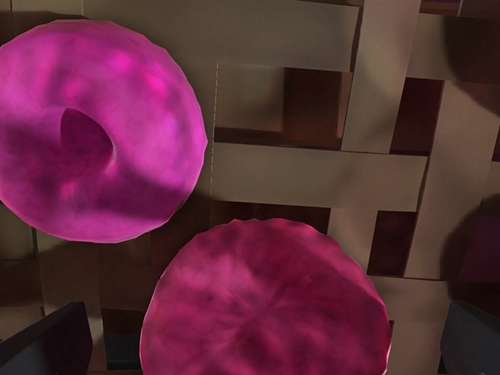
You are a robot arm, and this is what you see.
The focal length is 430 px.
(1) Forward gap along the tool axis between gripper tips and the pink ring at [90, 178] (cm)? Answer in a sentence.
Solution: Counting only the direction the gripper points, the pink ring at [90, 178] is ahead of the jaw tips by 1.5 cm.
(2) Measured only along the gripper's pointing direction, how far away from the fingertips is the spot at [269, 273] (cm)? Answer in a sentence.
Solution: Along the gripper's pointing direction, the spot at [269, 273] lies ahead of the fingertips by 1.6 cm.
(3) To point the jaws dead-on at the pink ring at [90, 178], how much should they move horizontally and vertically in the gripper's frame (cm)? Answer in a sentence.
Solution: Centering the claw on the pink ring at [90, 178] means moving it 4.1 cm left and 2.9 cm up.
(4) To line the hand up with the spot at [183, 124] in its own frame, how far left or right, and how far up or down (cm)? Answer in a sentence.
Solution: It's 1.9 cm left and 4.0 cm up in the gripper's frame.
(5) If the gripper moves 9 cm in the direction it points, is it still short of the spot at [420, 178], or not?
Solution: No
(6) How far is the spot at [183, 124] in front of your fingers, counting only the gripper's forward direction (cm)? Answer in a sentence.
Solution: The spot at [183, 124] lies ahead of the gripper tips, along the gripper axis, by 2.2 cm.
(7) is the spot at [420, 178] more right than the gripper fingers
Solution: Yes
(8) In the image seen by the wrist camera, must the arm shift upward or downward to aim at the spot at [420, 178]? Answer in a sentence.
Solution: Per the wrist feed, pointing the jaws at the spot at [420, 178] needs a move up.
